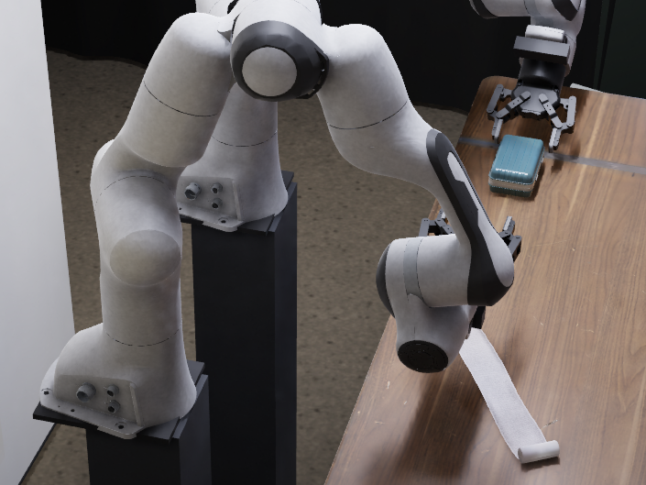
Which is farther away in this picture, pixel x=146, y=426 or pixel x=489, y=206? It's pixel x=489, y=206.
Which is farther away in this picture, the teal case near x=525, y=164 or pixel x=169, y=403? It's the teal case near x=525, y=164.
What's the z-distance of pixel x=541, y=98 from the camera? 335cm, roughly.
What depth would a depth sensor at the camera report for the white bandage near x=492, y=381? I'd say 293cm.
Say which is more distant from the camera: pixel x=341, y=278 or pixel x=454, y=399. Pixel x=341, y=278 is further away.
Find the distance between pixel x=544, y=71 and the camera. Estimated at 336cm.
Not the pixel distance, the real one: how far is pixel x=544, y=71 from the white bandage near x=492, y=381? roughly 66cm
